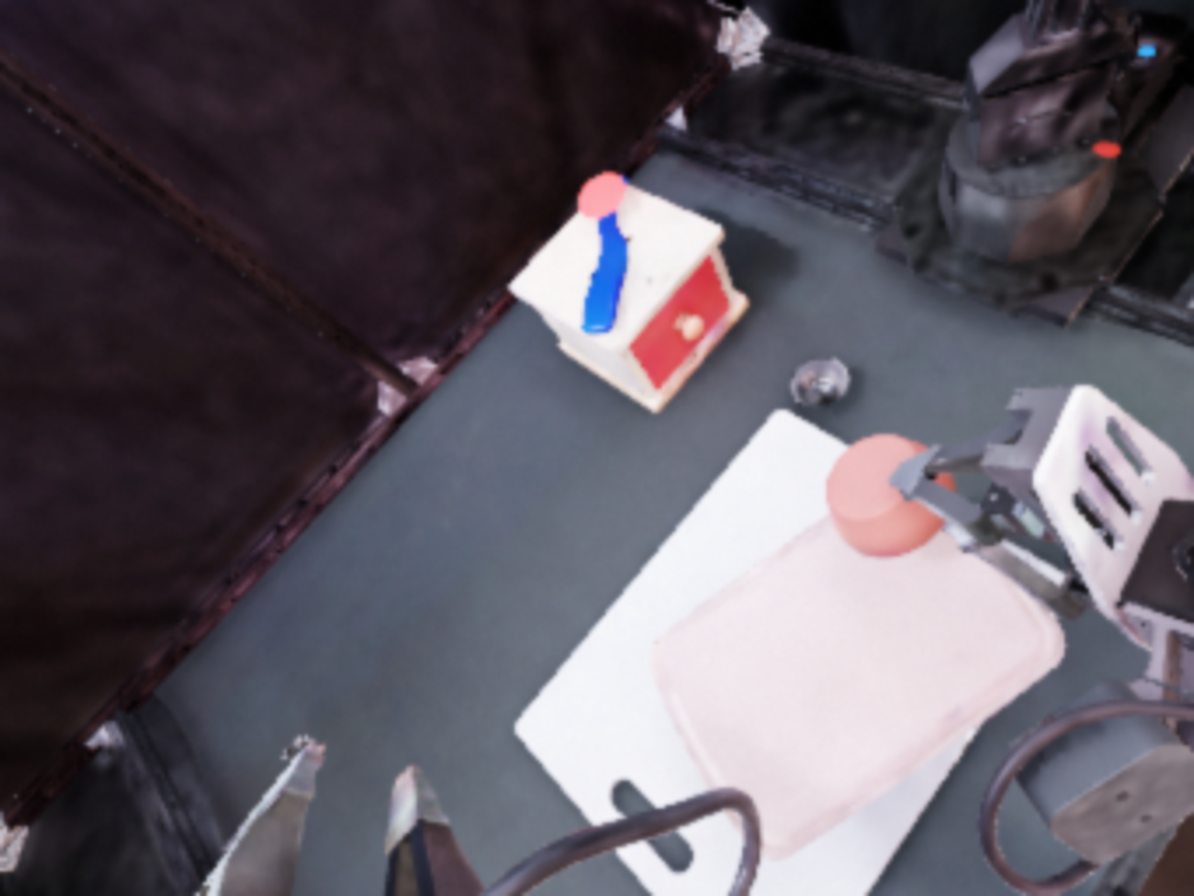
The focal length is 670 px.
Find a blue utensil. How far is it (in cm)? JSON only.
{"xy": [604, 320], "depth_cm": 56.0}
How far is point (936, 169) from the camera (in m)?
0.639
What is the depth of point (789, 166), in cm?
74.5
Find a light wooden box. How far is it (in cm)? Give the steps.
Position in the image: (653, 348)
Opposite edges: (566, 224), (713, 349)
Span in pixels = √((713 - 566)² + (349 - 224)²) = 193 px
True span ≈ 18.3 cm
Depth = focal length × true span / span in pixels = 670 × 18.3 / 193 = 63.5 cm
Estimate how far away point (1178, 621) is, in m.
0.215
